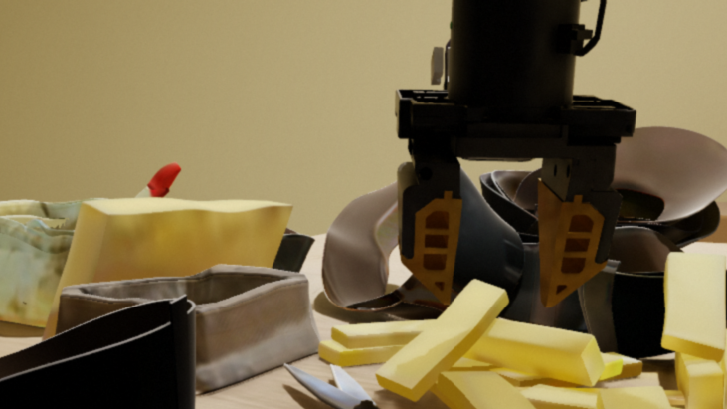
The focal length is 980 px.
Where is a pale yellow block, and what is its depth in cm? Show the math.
Pixel: (705, 324)
Endpoints: (665, 305), (725, 308)
Size in pixels = √((725 - 665)² + (308 - 305)²) = 60 px
Real size ≈ 3.3 cm
Depth = focal length · real size / size in pixels = 980 · 3.3 / 60 = 53.9 cm
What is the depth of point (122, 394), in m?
0.41
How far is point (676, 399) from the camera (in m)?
0.52
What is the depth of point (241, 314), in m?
0.56
